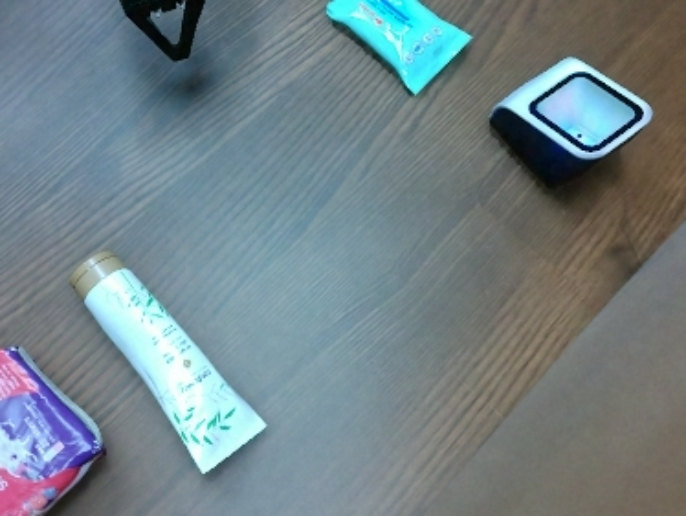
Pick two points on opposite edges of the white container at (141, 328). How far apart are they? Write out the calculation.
Real span ≈ 20.4 cm
Opposite edges: (88, 260), (235, 449)
Span in the image = √((235 - 88)² + (449 - 260)²) = 239 px
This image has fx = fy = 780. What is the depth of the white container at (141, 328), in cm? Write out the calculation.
Depth = focal length · real span / span in the image = 780 · 20.4 / 239 = 66.6 cm
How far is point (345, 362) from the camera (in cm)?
71.0
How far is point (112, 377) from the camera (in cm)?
69.3
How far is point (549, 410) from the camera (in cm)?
56.9
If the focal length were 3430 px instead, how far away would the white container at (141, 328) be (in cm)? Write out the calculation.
Depth = focal length · real span / span in the image = 3430 · 20.4 / 239 = 292.8 cm
